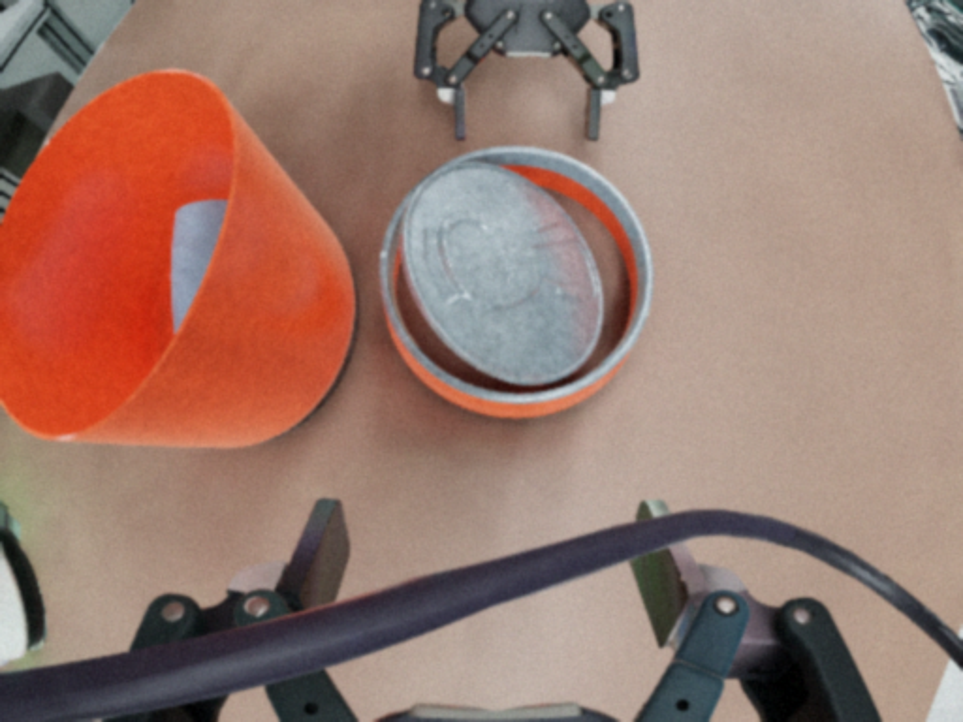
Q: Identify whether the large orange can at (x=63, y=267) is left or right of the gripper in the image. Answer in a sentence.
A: For the large orange can, it's left.
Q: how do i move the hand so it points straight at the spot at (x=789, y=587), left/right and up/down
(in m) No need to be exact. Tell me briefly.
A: About 0.23 m to the right and 0.17 m down.
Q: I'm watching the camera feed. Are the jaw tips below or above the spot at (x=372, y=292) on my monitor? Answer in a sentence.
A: The jaw tips appear below the spot at (x=372, y=292) in the photo.
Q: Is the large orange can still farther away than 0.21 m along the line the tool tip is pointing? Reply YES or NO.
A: NO
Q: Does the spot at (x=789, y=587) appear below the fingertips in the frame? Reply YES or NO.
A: YES.
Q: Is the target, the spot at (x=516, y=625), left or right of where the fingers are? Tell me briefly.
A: Right!
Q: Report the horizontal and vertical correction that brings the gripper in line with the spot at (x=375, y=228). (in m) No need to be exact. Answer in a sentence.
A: Move 0.08 m to the left and 0.06 m up to align with the spot at (x=375, y=228).
